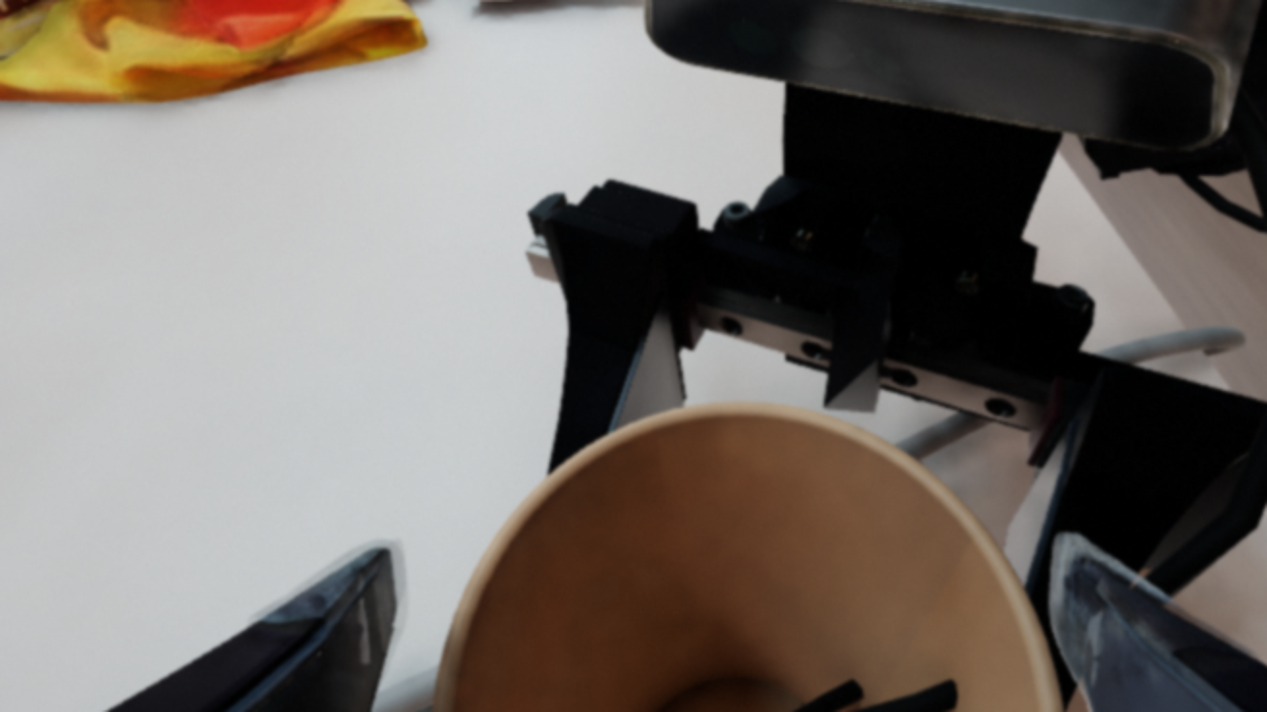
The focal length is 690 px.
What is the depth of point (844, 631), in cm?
13.7
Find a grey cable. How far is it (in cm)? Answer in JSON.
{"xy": [1120, 353], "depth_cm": 23.1}
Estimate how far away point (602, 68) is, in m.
0.433
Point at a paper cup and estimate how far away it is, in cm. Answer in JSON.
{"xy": [741, 513], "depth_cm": 13.0}
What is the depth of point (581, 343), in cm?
13.9
